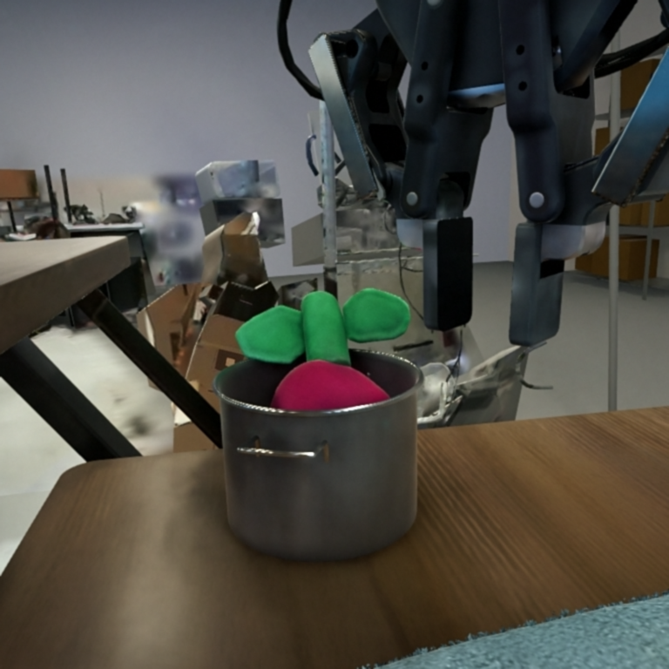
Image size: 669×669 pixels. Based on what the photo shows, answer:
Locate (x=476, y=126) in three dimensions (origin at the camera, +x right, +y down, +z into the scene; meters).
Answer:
(0.046, -0.068, 0.198)

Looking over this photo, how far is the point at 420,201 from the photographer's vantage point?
194 mm

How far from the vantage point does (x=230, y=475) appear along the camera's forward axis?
0.860 ft

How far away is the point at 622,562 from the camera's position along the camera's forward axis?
0.791 feet

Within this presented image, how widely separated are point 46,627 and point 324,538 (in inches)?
4.10

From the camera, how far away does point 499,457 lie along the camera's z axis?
1.108ft

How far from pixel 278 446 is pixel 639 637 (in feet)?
0.44

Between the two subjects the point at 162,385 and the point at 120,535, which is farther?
the point at 162,385

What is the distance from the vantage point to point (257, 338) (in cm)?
30.7

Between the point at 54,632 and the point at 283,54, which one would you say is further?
the point at 283,54

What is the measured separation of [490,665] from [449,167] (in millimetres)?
146

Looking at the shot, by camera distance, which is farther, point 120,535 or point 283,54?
point 283,54

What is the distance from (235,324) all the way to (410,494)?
4.824 ft

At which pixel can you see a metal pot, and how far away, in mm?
(292, 488), 240 mm

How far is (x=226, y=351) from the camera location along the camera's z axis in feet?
5.59

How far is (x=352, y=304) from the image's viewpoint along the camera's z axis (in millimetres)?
311

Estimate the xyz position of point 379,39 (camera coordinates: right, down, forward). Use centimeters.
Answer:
(1.5, -9.9, 20.4)

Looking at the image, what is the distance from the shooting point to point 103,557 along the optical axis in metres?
0.26

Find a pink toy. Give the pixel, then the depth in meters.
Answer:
[320, 313], 0.305 meters
